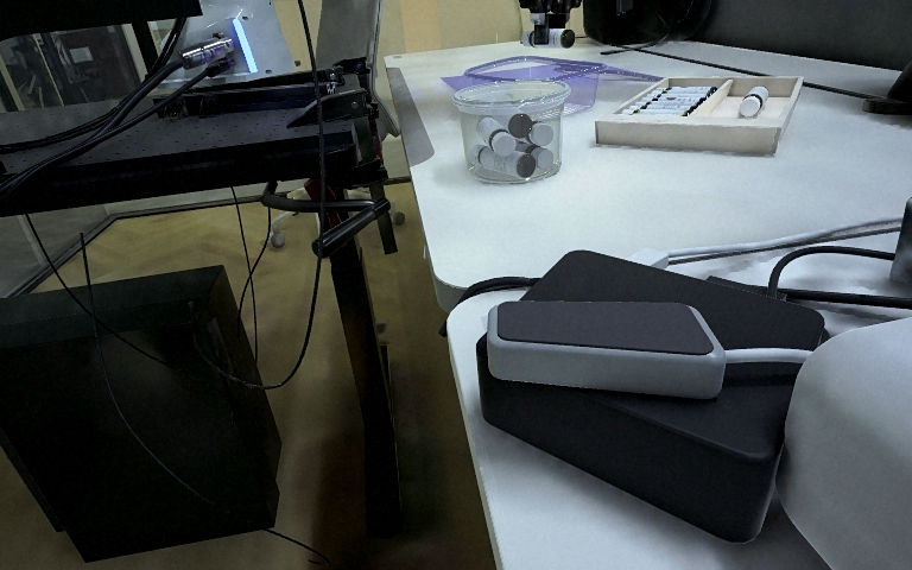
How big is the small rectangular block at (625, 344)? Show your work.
True size ≈ 8.2 cm
Edges: (486, 331), (725, 354)
Apparent size = sqrt((725 - 486)^2 + (354 - 331)^2) = 240 px
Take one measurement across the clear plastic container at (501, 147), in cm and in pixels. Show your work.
True size ≈ 9.8 cm
Edges: (463, 144), (562, 138)
Apparent size = sqrt((562 - 463)^2 + (144 - 138)^2) = 99 px
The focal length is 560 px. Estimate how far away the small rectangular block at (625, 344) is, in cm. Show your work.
Depth = focal length * true size / apparent size = 560 * 8.2 / 240 = 19.1 cm
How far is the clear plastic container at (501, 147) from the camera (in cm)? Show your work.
Depth = focal length * true size / apparent size = 560 * 9.8 / 99 = 55.4 cm
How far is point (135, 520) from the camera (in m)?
1.021
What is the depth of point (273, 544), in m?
1.050
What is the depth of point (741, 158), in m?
0.548
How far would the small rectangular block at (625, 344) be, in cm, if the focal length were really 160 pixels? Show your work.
Depth = focal length * true size / apparent size = 160 * 8.2 / 240 = 5.5 cm
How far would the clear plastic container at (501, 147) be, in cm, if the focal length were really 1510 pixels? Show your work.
Depth = focal length * true size / apparent size = 1510 * 9.8 / 99 = 149.5 cm
